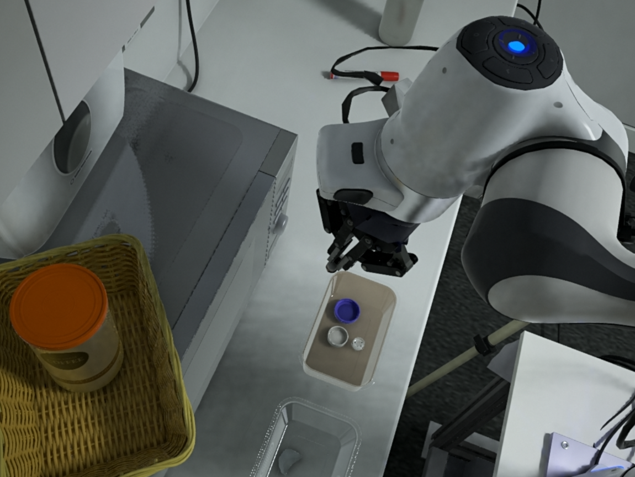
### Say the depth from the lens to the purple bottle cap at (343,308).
approximately 986 mm

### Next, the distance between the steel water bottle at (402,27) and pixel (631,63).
approximately 1324 mm

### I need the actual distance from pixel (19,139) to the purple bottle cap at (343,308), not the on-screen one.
approximately 746 mm

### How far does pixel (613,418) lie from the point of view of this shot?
approximately 1149 mm

